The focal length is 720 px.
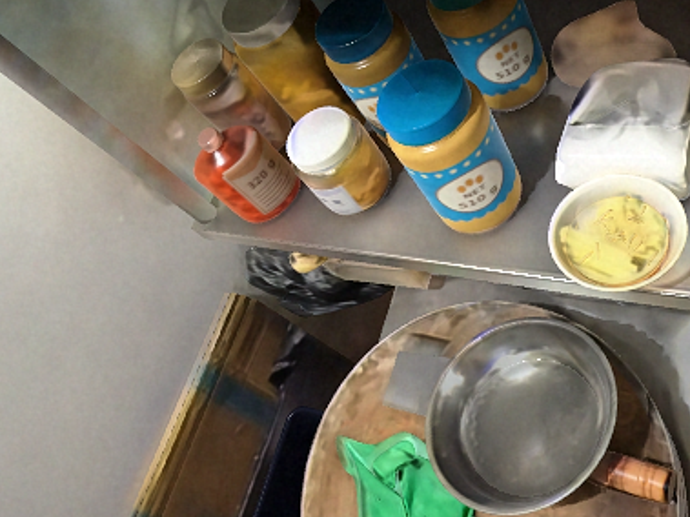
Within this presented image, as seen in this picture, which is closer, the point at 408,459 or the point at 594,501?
the point at 594,501

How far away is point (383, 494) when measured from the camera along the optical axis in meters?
0.812

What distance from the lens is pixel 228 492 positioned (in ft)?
3.839

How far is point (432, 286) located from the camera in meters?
1.015

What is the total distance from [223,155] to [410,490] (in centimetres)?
41.5

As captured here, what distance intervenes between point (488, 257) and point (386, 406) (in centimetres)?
27.9

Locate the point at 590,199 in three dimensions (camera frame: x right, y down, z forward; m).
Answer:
(0.216, -0.052, 0.612)

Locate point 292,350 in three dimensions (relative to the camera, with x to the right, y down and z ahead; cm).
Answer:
(-8.9, 15.9, 126.4)

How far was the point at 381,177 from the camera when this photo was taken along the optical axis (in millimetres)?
744

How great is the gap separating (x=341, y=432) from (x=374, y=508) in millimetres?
106

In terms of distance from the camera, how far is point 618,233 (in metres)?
0.582

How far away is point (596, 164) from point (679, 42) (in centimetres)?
19.1

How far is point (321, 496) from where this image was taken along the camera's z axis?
2.815 feet

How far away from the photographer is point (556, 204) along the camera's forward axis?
2.173 feet

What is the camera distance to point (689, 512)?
0.736 m

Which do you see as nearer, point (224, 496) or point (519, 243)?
point (519, 243)

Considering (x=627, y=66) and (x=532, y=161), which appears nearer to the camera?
(x=627, y=66)
